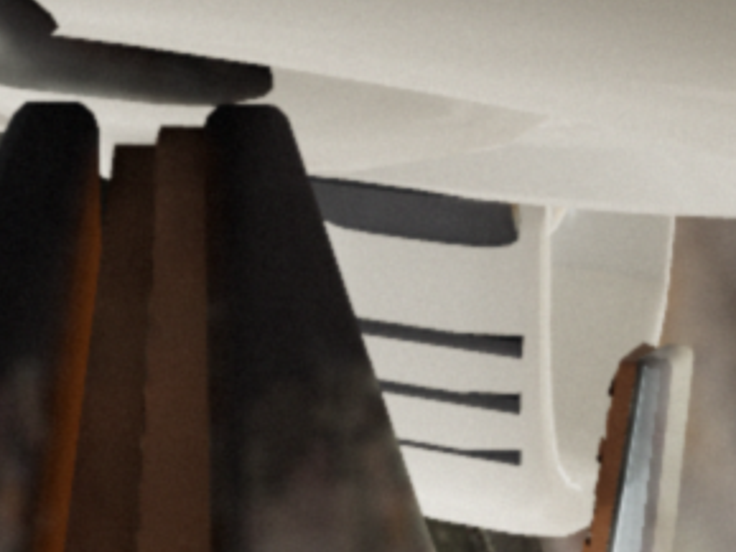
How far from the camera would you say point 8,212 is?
0.219 ft

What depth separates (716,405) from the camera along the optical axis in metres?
0.416

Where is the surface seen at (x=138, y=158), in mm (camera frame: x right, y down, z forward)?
(-10, -5, 78)

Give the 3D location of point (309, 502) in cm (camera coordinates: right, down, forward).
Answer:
(-0.2, 0.6, 4.8)

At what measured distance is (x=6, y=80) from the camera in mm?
86

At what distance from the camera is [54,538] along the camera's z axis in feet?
0.177

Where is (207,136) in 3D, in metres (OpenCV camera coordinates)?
(-0.007, -0.006, 0.078)

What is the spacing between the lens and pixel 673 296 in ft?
1.306

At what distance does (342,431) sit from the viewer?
2.03 inches

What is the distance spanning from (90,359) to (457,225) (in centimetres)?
9.2

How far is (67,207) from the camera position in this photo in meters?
0.068

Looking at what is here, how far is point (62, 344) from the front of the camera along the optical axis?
0.192ft

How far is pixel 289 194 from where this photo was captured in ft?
0.230
